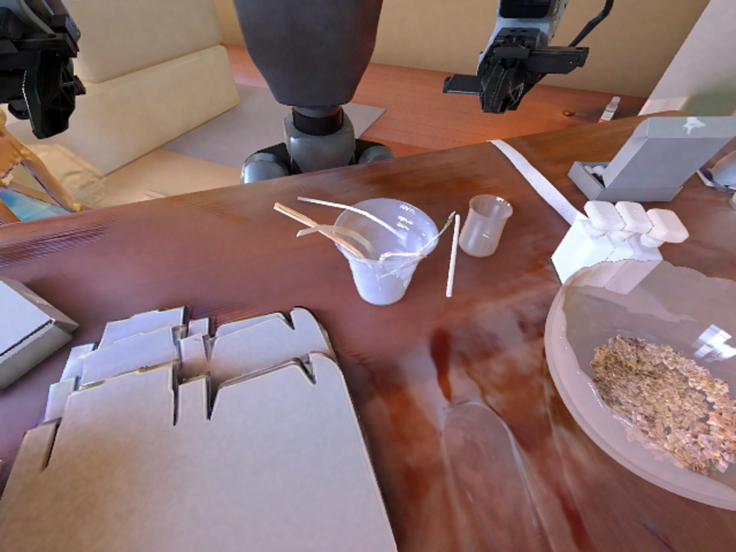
1. Checking: how far is the translucent scalloped bowl seen at column 652, row 296 from my camera right now?
A. 1 inch B. 6 inches C. 12 inches D. 3 inches
C
2. What is the distance between the camera and the grey cardboard box seen at column 681, row 144?
A. 149 inches B. 70 inches C. 16 inches D. 33 inches
C
3. Is the surface at column 213, row 545 more in the foreground than the surface at column 646, row 384?
A. Yes B. No
A
